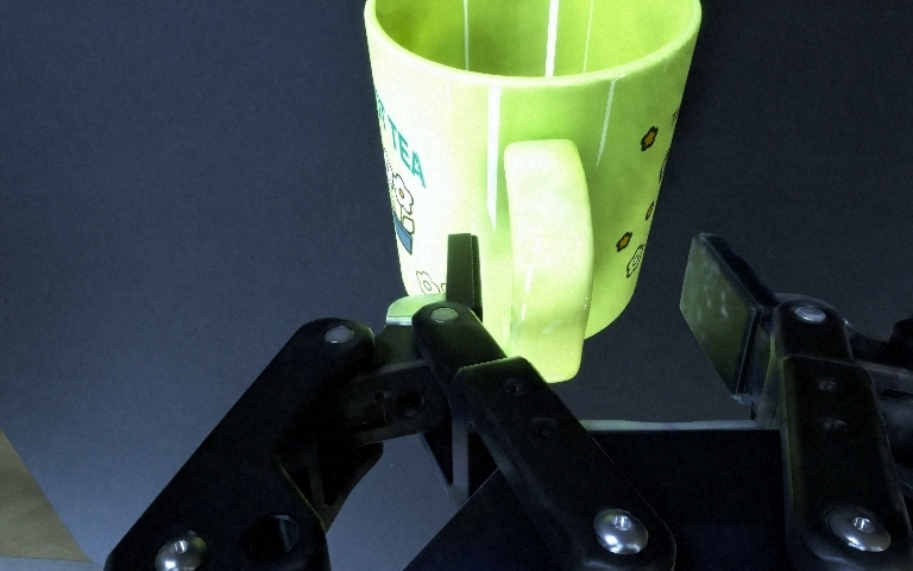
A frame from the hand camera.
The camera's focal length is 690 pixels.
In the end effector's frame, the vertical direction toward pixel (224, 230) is down.
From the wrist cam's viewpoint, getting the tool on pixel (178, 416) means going down.
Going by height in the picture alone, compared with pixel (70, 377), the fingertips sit higher.
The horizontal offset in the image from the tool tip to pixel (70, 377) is 235 millimetres left.
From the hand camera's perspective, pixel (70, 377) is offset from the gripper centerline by 136 millimetres down.
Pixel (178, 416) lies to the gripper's left.
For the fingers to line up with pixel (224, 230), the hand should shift 129 millimetres left.
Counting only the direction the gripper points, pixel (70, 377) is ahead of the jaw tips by 143 millimetres.
